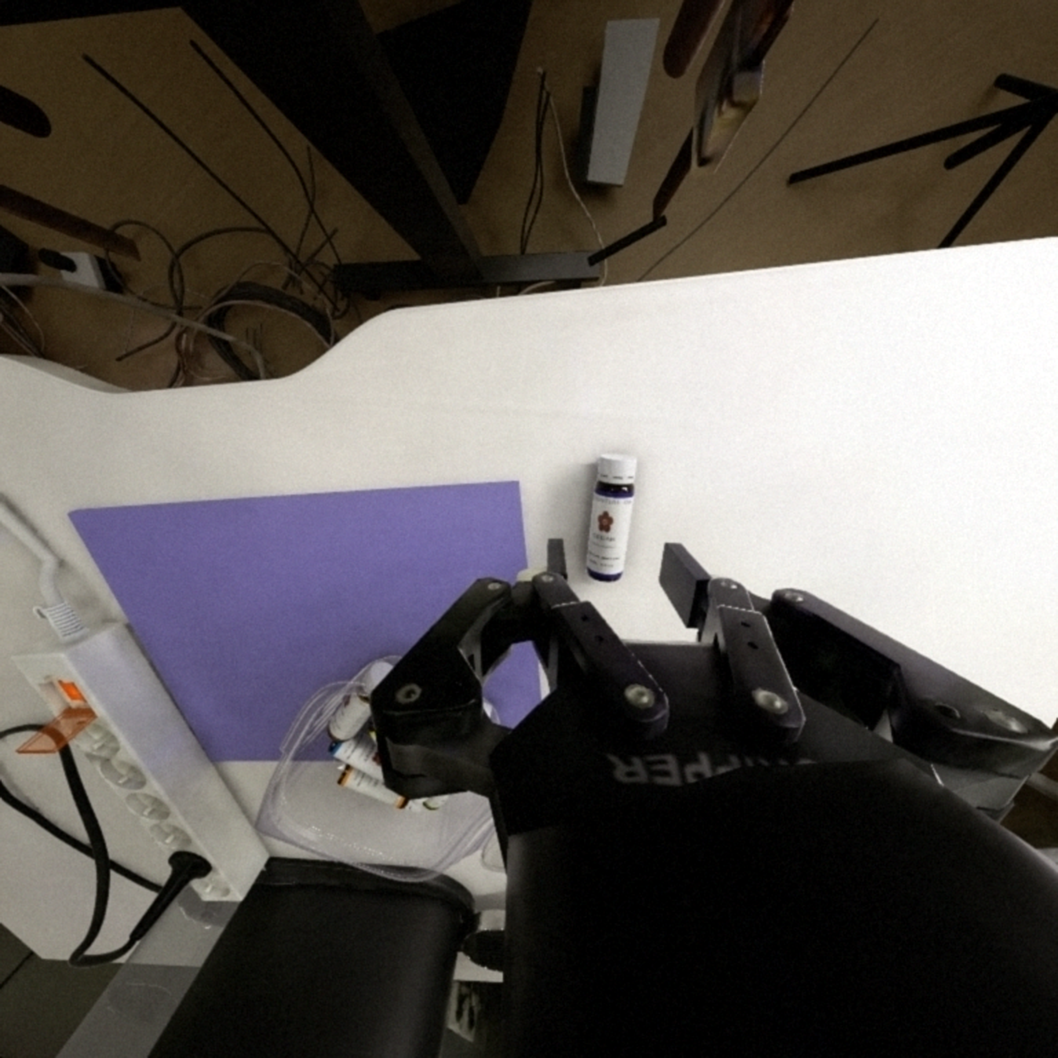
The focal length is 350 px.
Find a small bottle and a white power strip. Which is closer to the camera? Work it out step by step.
Small bottle: at (609, 546), depth ~ 21.5 cm
White power strip: at (84, 661), depth ~ 26.4 cm
Depths: 21.5 < 26.4
Answer: small bottle
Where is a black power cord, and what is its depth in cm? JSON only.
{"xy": [81, 803], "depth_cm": 26.1}
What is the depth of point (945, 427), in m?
0.203
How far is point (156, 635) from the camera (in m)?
0.291
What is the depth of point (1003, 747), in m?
0.068
